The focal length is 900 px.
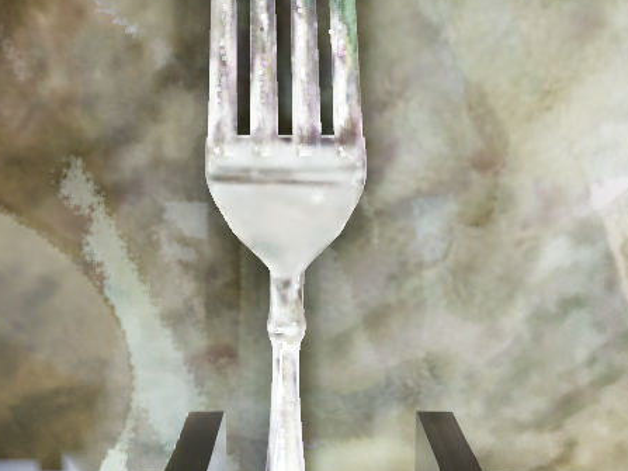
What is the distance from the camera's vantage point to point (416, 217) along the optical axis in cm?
17.8

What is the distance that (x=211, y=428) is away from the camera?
16.6cm

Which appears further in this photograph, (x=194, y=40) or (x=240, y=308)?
(x=240, y=308)

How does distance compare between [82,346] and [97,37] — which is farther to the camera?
[82,346]

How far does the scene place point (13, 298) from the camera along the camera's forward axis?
0.605 feet

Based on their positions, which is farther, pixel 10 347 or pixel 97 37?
pixel 10 347

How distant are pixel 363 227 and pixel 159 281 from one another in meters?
0.04

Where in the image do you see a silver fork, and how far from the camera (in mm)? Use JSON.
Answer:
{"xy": [266, 203], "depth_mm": 170}

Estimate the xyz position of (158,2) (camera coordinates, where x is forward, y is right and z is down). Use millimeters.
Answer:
(156, -27, -41)

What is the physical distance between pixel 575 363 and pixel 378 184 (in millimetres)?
62

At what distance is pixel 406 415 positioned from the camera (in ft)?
0.66

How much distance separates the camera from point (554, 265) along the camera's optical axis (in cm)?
18.4

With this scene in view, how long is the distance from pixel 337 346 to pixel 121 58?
0.247 ft

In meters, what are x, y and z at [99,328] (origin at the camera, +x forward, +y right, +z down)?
(0.189, -0.045, 0.019)

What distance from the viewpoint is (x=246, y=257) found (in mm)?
181

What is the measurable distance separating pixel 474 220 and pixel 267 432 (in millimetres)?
68

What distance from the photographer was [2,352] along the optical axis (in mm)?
191

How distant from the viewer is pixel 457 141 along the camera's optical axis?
17.0cm
